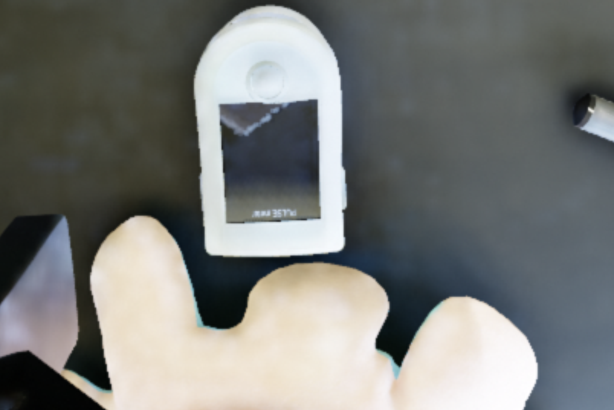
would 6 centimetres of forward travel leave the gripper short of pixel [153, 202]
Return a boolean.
True

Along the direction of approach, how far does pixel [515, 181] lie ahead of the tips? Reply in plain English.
Pixel [515, 181] lies ahead of the gripper tips, along the gripper axis, by 11.2 centimetres.

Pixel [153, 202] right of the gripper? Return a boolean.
False

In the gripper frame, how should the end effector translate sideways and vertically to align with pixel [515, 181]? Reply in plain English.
To line the gripper up with pixel [515, 181] in its own frame, it should move 5.3 centimetres to the right and 2.6 centimetres down.

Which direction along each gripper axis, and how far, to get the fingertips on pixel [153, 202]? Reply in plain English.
The TCP reaches pixel [153, 202] after a tool-frame translation of 5.2 centimetres to the left, 3.2 centimetres down and 11.2 centimetres forward.

